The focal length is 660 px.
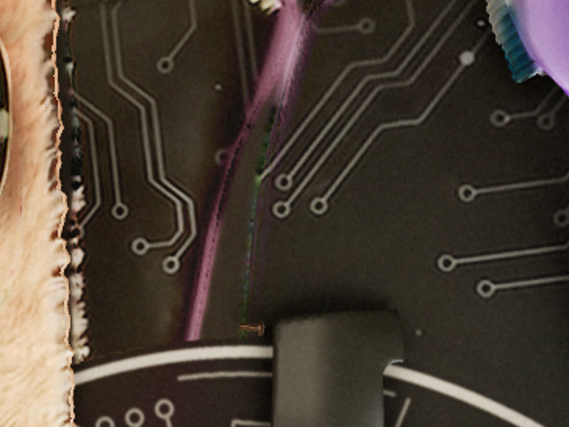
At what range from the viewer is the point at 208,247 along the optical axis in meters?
0.149

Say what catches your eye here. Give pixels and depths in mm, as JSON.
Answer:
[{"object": "purple toothbrush", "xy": [549, 36], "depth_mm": 138}]

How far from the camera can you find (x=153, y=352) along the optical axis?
5.79 inches

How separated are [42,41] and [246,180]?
0.183 feet

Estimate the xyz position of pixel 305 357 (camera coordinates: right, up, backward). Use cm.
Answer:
(0.4, -3.1, -14.2)

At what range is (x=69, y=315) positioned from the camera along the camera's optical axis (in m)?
0.147

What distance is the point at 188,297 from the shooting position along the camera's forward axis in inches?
5.84

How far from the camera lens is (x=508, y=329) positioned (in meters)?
0.150

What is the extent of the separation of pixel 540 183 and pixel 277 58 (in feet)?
0.212

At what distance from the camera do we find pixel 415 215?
0.497 ft

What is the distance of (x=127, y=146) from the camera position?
15.1 centimetres

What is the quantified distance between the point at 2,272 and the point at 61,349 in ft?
0.074

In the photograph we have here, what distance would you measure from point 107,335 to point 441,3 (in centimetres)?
10.7

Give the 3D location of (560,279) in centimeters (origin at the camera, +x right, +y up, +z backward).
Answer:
(5.9, -1.4, -15.1)

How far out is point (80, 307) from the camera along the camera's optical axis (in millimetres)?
147
